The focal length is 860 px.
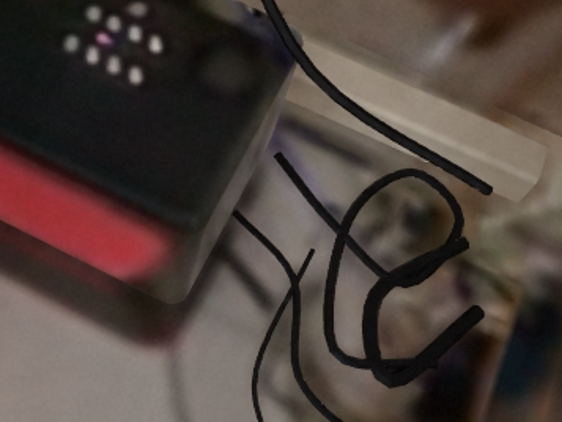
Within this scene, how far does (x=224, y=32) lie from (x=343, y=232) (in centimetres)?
14.1

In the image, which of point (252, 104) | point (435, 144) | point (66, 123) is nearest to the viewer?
point (66, 123)

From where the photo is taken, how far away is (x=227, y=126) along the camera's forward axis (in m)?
0.40

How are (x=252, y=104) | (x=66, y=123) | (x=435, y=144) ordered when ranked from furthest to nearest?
(x=435, y=144), (x=252, y=104), (x=66, y=123)

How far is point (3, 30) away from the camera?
0.40 metres

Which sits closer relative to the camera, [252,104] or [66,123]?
[66,123]

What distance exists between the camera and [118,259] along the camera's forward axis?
43.5cm

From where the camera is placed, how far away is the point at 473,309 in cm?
49.2

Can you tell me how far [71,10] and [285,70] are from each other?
11.0 cm

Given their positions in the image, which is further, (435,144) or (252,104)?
(435,144)

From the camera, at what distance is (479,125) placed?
1.721 ft

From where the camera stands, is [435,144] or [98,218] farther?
[435,144]

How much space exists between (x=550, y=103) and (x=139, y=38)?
0.27 metres

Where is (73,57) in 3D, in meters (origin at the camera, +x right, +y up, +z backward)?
(-0.099, 0.074, -0.403)

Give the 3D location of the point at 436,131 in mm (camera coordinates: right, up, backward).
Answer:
(92, 47, -517)

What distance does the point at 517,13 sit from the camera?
1.654 ft

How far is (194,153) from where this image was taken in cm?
39.1

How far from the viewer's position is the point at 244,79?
416 mm

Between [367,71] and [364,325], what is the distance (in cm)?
15.6

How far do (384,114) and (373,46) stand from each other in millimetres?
74

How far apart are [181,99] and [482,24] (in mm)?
211

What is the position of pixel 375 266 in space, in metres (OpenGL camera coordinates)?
(0.053, -0.032, -0.493)

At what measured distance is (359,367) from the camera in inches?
18.33
